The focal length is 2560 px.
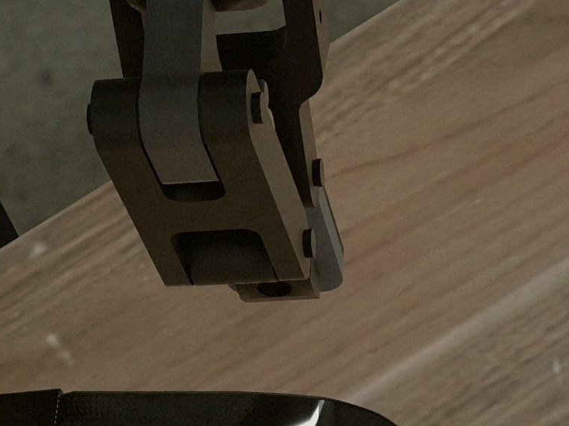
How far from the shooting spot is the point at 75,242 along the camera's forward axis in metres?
0.784

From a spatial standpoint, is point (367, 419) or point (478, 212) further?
point (478, 212)

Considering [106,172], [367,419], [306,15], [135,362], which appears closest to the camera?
[306,15]

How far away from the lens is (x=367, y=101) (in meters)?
0.792

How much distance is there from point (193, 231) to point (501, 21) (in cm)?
39.8

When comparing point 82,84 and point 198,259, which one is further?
point 82,84

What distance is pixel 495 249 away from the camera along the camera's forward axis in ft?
2.484

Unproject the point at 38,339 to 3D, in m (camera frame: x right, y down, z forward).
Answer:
(-0.074, 0.038, 0.769)

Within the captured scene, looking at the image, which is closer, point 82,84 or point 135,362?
point 135,362

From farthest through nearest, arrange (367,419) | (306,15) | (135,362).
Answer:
(135,362) → (367,419) → (306,15)

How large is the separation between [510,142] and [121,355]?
0.439 ft

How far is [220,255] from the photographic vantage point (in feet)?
1.406

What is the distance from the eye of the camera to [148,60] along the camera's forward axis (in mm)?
391

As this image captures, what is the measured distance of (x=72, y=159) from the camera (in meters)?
1.864

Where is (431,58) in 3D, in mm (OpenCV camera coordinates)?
(46, -48, 796)

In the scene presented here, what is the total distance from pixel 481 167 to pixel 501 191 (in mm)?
11

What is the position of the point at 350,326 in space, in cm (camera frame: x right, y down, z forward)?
(1.9, 3.3, 75.3)

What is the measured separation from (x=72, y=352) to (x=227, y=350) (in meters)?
0.047

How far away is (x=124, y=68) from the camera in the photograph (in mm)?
433

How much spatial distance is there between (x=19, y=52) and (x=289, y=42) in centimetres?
151.1

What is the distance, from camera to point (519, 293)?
74.8cm

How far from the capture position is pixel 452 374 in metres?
0.739
